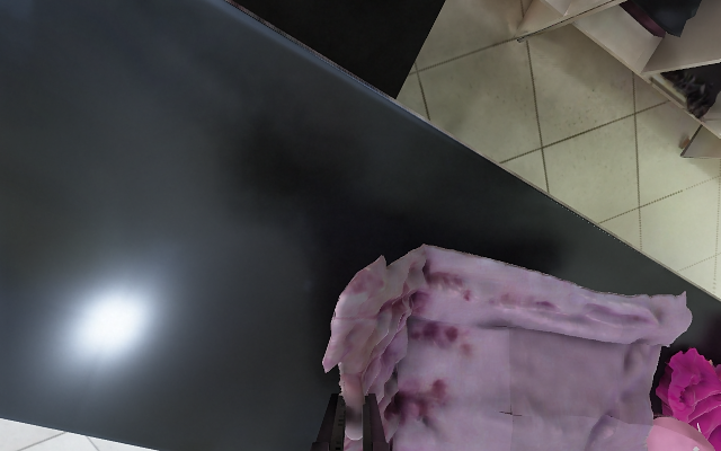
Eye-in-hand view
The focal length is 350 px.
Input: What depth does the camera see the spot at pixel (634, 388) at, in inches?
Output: 10
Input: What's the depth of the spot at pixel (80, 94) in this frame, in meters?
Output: 0.20
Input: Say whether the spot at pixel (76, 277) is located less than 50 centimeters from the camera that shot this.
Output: Yes.
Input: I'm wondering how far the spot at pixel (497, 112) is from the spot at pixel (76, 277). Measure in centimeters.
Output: 139
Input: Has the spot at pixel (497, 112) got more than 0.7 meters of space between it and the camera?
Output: Yes.
